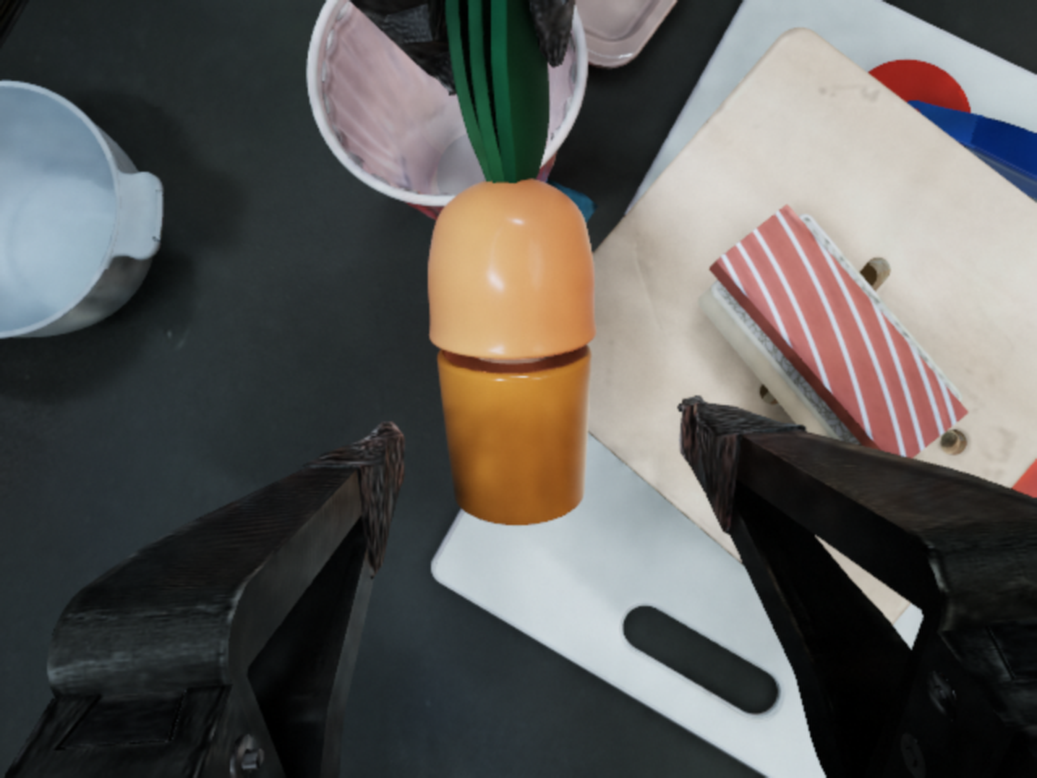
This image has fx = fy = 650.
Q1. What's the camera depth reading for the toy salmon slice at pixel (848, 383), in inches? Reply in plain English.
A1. Roughly 7.0 in.

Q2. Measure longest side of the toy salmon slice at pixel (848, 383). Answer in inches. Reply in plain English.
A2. About 2.9 in, I think.

